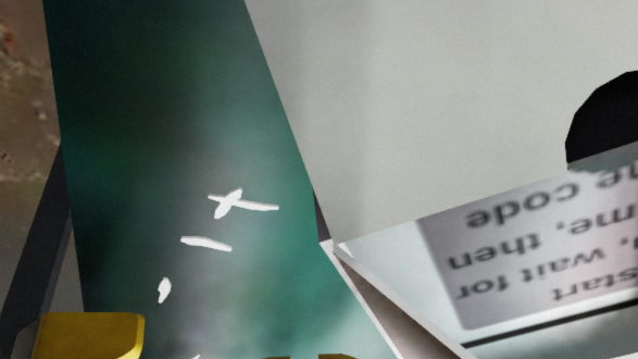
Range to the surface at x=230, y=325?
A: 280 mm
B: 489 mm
A
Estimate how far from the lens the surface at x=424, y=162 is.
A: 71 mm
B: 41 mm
A
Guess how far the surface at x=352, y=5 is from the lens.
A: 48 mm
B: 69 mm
B
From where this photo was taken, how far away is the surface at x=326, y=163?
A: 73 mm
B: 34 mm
A
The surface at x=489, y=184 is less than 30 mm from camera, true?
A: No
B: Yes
A
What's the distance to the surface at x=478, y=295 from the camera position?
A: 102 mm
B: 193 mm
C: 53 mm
A
